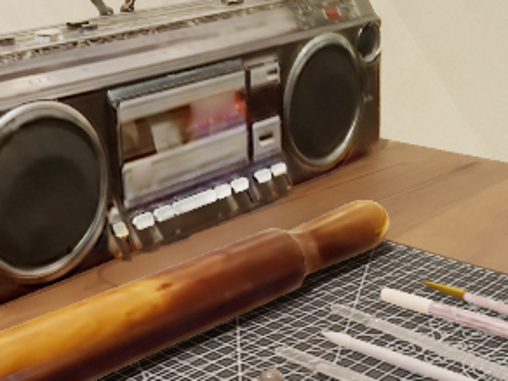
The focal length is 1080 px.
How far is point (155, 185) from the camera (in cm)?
74.6
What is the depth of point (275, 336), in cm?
61.7
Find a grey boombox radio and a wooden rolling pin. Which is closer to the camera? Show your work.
Grey boombox radio: at (166, 112), depth ≈ 73.9 cm
Wooden rolling pin: at (4, 374), depth ≈ 50.8 cm
Comparison: 50.8 < 73.9
Closer: wooden rolling pin
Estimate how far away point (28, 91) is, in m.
0.651
